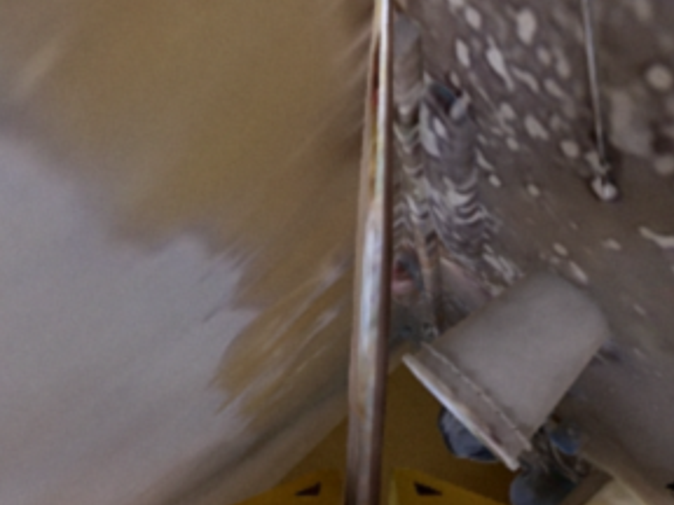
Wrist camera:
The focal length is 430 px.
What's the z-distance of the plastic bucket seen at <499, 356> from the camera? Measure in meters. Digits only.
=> 0.441
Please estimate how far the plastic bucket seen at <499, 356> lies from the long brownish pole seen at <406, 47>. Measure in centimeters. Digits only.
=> 30.1
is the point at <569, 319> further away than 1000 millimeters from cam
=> no
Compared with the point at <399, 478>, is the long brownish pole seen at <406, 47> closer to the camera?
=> no
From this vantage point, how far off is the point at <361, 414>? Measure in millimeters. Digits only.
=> 62
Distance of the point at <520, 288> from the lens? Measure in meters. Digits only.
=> 0.494
